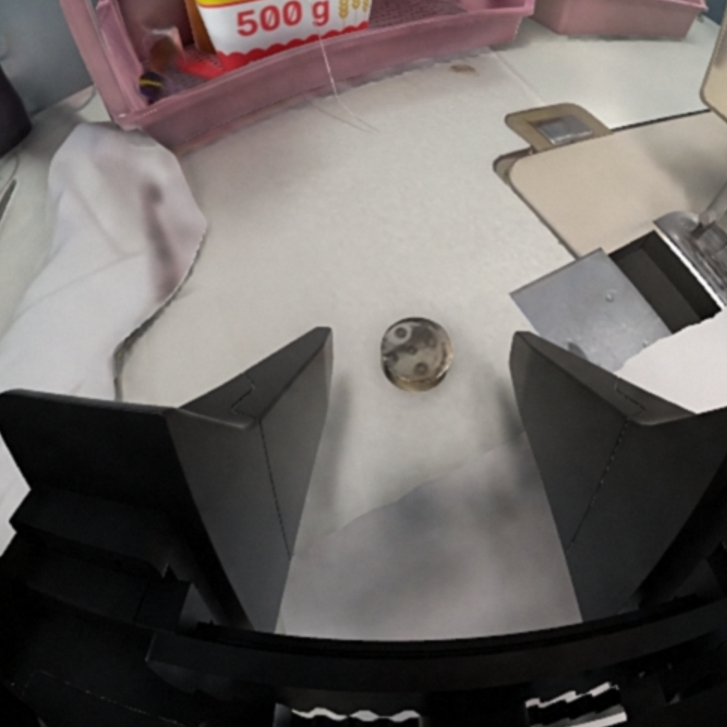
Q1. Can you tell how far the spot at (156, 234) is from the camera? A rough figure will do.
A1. I'd estimate 16 centimeters.

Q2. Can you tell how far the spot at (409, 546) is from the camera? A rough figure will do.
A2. I'd estimate 11 centimeters.

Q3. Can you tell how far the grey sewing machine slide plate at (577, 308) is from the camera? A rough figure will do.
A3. I'd estimate 14 centimeters.

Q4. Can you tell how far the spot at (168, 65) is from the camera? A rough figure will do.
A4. I'd estimate 21 centimeters.

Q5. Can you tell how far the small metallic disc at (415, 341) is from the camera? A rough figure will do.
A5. I'd estimate 13 centimeters.

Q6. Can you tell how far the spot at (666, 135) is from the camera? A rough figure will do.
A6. I'd estimate 19 centimeters.

